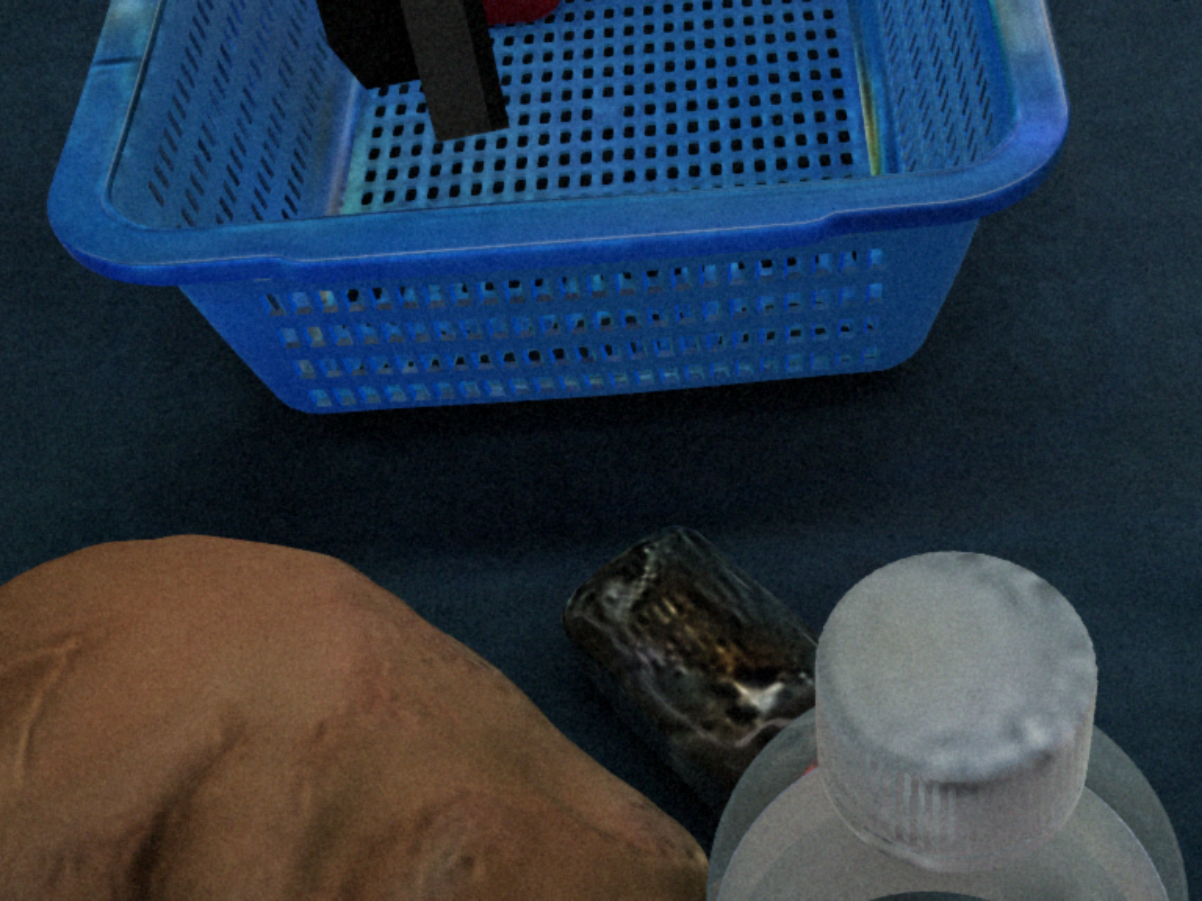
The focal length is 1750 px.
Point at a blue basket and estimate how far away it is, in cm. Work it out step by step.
Location: (1002, 97)
Opposite edges: (47, 206), (1007, 206)
Apparent span = 1007 − 47 = 960 px
Physical span ≈ 24.2 cm
Distance from the camera = focal length × physical span ÷ apparent span = 1750 × 24.2 ÷ 960 = 44.1 cm
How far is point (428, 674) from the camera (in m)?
0.340
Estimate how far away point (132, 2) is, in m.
0.502
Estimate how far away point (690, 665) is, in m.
0.429
